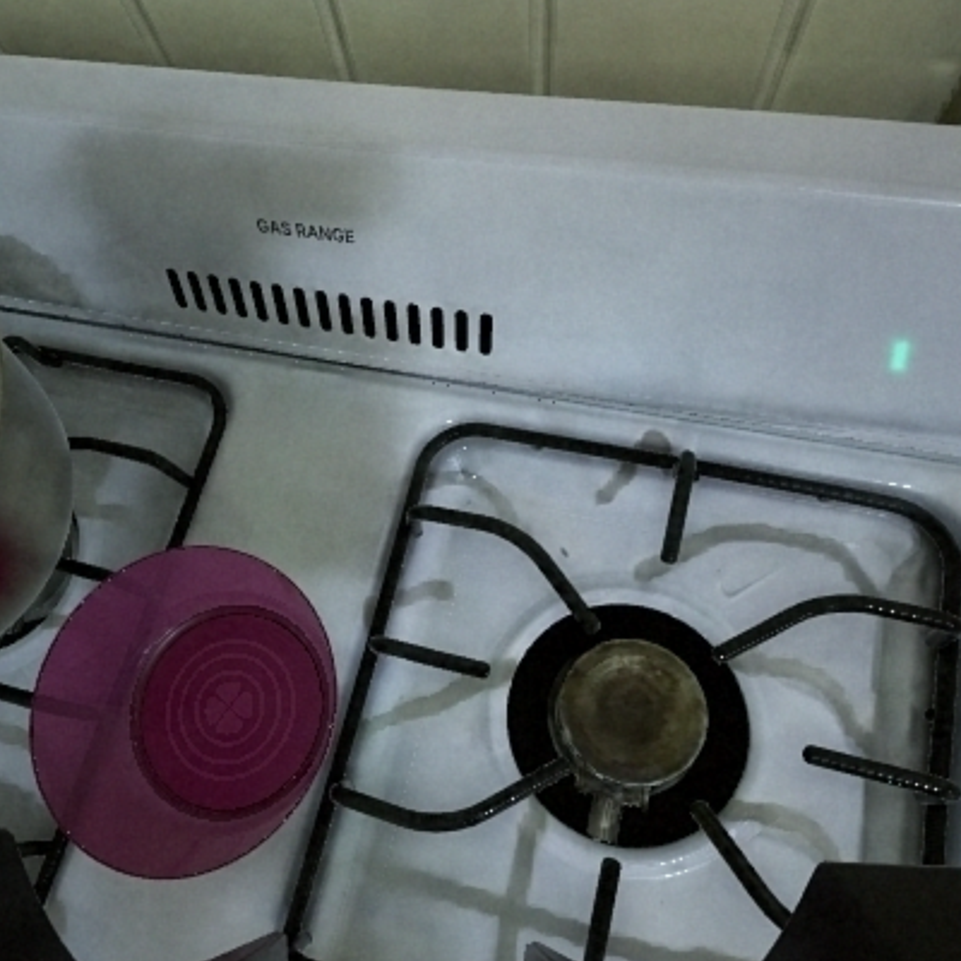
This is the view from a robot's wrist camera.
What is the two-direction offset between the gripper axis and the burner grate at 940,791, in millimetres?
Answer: Right by 174 mm and down by 26 mm
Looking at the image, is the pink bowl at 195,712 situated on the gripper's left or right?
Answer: Left
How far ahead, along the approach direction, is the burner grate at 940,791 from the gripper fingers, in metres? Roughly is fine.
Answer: 0.08 m
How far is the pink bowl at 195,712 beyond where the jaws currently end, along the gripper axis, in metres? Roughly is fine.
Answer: 0.15 m
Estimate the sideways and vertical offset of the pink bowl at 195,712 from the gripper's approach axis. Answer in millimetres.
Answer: Left by 97 mm and down by 42 mm
